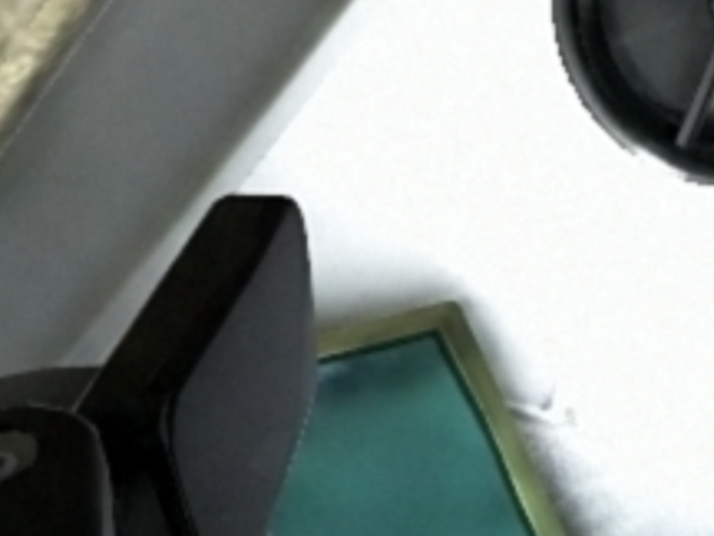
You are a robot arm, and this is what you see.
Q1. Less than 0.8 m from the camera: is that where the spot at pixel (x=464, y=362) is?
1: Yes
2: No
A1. 1

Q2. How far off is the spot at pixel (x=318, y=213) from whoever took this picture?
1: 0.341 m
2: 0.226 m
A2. 1

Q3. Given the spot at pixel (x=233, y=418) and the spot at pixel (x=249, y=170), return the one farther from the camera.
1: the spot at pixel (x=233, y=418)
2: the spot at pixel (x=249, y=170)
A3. 2

